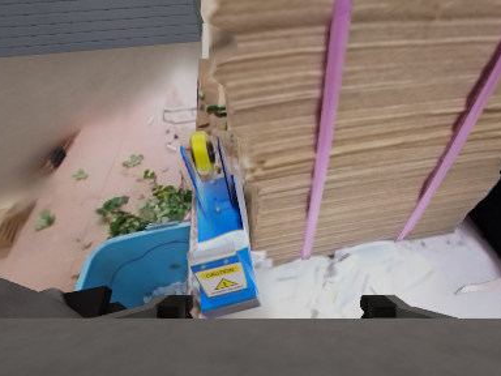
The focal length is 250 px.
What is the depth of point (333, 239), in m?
0.302
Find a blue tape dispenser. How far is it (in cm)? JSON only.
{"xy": [225, 248], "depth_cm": 20.6}
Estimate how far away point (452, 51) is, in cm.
17.1
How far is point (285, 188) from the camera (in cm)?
22.5
